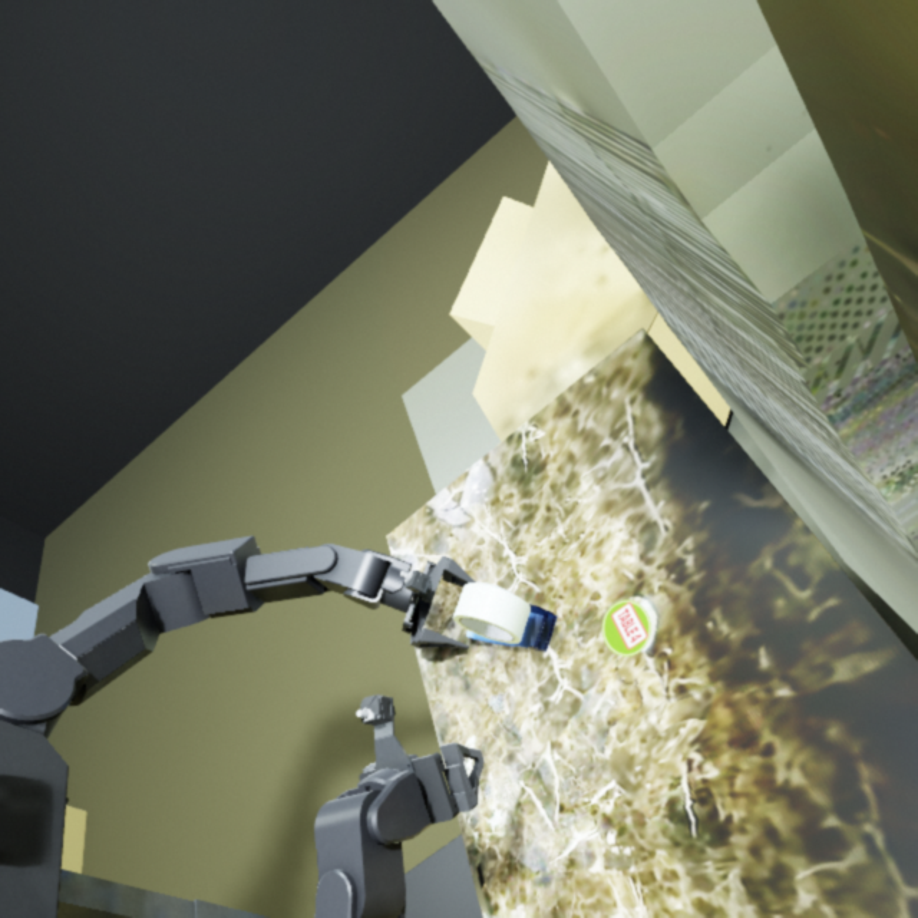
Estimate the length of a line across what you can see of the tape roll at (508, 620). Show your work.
Physical size ≈ 9.7 cm
Opposite edges: (459, 602), (526, 624)
Apparent size = √((526 - 459)² + (624 - 602)²) = 71 px
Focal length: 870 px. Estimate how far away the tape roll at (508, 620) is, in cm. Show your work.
Distance = focal length × physical size / apparent size = 870 × 9.7 / 71 = 118.9 cm
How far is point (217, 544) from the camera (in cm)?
137.7
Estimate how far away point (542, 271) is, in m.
2.170
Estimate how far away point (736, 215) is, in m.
0.643
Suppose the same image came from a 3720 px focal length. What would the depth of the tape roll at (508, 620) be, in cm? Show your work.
Distance = focal length × physical size / apparent size = 3720 × 9.7 / 71 = 508.2 cm
